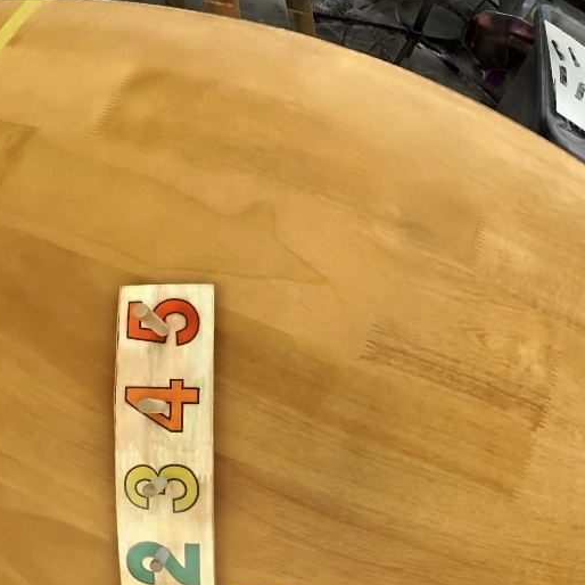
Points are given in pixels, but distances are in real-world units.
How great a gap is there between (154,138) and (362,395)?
21.0 centimetres

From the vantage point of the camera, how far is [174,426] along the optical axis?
215 mm

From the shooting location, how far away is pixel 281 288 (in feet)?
0.821

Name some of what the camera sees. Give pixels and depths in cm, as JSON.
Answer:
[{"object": "wooden holder", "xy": [179, 533], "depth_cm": 20.0}]

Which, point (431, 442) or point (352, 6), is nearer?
point (431, 442)

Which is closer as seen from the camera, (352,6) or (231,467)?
(231,467)

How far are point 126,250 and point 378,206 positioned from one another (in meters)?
0.157

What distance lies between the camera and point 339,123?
11.12 inches

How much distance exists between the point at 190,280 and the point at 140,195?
0.219 feet

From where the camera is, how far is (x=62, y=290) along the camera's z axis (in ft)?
0.784

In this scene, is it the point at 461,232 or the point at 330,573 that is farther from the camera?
the point at 461,232

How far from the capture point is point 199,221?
25.6cm

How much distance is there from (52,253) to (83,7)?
0.242 metres

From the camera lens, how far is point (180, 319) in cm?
22.9

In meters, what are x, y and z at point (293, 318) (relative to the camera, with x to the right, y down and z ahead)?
(0.000, 0.014, 0.246)

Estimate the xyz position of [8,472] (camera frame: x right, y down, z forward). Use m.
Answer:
(-0.172, 0.107, 0.208)

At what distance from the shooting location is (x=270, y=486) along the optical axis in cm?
22.2

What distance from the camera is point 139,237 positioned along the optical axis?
251mm
